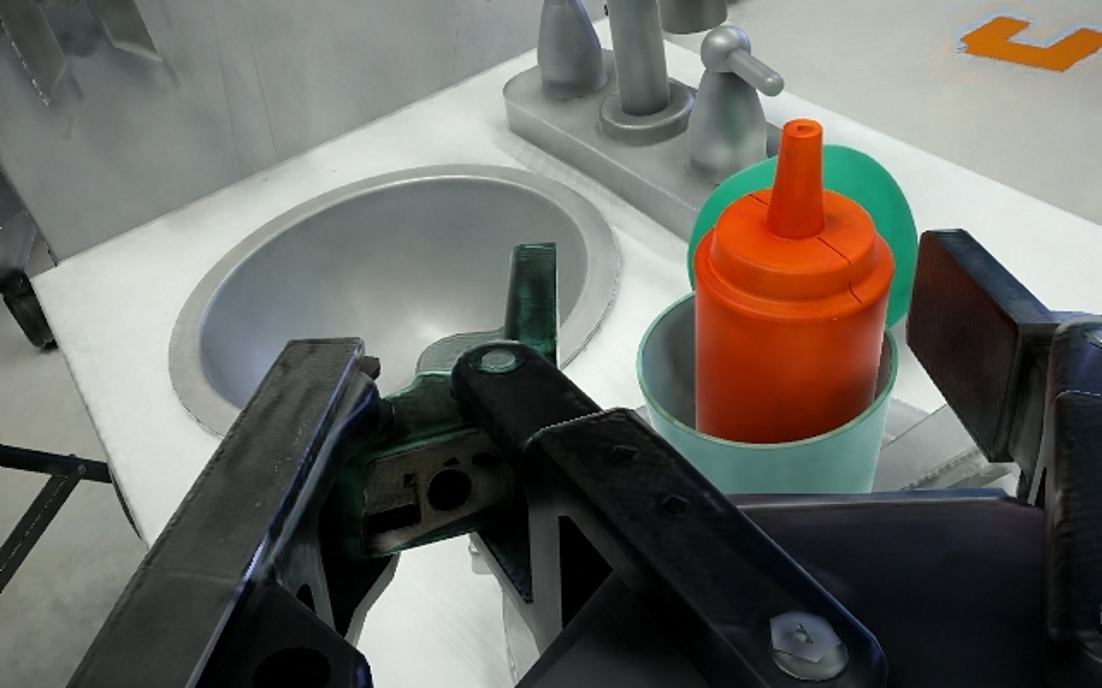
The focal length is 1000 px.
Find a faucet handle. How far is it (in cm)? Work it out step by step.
Position in the image: (575, 49)
Endpoints: (537, 52), (600, 43)
Size in the image = √((600 - 537)² + (52 - 43)²) = 64 px
True size ≈ 2.7 cm
Depth = focal length × true size / size in the image = 1000 × 2.7 / 64 = 42.2 cm
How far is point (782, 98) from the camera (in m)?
0.422
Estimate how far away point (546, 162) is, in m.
0.415
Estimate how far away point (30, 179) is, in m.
0.398
